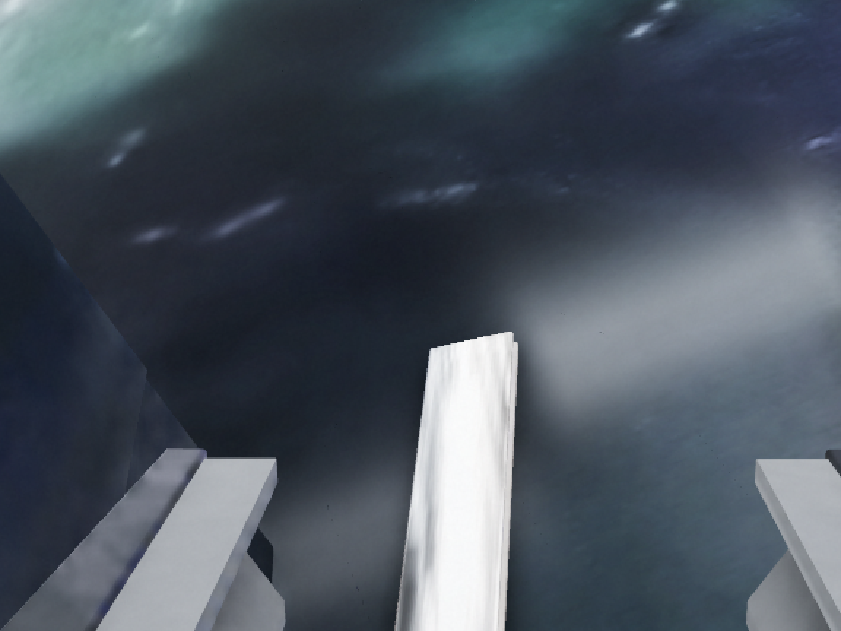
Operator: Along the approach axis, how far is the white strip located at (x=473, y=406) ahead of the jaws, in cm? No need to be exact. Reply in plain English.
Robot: The approach depth from the fingertips to the white strip located at (x=473, y=406) is about 20 cm.
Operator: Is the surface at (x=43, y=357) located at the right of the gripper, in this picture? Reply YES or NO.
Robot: NO
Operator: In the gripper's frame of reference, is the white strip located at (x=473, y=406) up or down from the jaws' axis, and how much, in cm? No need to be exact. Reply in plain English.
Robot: In the tool frame, the vertical correction needed to align with the white strip located at (x=473, y=406) is 6 cm down.
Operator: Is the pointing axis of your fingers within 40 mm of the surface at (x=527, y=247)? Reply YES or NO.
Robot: YES
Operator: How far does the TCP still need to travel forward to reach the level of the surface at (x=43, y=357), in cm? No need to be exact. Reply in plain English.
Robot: For the fingertips to be even with the surface at (x=43, y=357), the arm must advance 11 cm.
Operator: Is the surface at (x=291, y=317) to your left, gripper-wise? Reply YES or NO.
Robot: YES
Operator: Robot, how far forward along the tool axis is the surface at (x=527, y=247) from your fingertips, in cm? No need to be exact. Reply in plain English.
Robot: The gripper's remaining advance to be level with the surface at (x=527, y=247) is 27 cm.
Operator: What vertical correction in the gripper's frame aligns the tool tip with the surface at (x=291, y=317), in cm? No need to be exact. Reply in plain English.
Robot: In gripper coordinates, the vertical correction needed to align with the surface at (x=291, y=317) is 5 cm down.
